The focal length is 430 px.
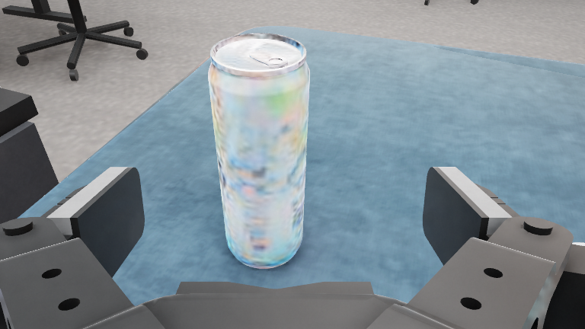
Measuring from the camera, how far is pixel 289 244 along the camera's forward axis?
0.941 ft

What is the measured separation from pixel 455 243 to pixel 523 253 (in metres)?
0.04

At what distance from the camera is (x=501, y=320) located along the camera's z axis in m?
0.05

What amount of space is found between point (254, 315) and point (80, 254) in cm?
2.8

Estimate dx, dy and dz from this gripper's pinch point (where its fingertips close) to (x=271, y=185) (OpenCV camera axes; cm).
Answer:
(-0.9, 0.4, 11.3)

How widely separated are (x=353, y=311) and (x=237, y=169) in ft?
0.61

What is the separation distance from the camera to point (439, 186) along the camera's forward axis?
0.12 m

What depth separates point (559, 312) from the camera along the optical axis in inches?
3.18

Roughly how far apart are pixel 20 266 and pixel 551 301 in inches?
3.57

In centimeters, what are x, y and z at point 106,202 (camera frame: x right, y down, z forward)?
(-4.6, 0.9, 10.4)

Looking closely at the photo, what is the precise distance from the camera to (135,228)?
0.12m

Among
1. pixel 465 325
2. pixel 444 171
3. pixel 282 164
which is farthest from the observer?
pixel 282 164

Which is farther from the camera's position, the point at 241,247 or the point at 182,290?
the point at 241,247

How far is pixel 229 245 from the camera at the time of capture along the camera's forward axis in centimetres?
29.7

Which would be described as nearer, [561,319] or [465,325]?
[465,325]

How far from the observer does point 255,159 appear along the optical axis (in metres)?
0.23

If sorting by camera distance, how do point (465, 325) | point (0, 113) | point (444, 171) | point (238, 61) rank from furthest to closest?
1. point (0, 113)
2. point (238, 61)
3. point (444, 171)
4. point (465, 325)

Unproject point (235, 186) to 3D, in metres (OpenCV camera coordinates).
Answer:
(-0.033, 0.013, 0.252)

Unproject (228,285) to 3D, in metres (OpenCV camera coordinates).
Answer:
(-0.010, 0.020, 0.069)

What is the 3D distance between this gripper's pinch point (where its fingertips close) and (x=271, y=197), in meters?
0.12

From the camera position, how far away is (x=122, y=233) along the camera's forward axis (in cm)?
11.4

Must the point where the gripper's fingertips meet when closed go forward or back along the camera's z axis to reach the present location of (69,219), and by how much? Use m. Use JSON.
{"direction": "back", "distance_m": 0.044}

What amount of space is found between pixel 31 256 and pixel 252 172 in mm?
178

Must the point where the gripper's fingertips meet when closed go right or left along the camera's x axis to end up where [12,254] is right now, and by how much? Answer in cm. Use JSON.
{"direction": "left", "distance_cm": 4.6}

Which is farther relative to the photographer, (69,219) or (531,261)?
(69,219)

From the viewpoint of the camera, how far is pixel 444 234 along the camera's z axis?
0.11 metres

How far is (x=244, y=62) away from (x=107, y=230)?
5.35 inches
